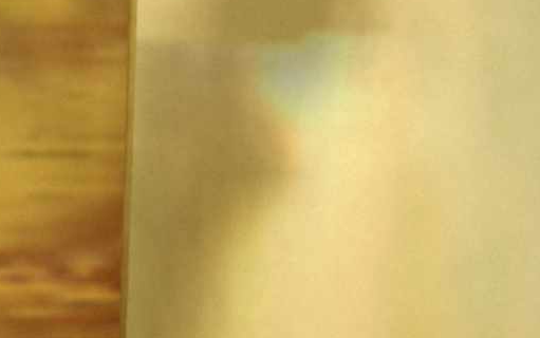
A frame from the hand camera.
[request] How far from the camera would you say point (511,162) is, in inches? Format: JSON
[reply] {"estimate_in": 13.8}
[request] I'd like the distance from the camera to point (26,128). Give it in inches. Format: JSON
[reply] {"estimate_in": 47.9}
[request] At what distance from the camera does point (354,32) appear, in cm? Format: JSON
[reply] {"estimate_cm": 34.6}
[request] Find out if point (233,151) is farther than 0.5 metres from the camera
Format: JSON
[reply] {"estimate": false}
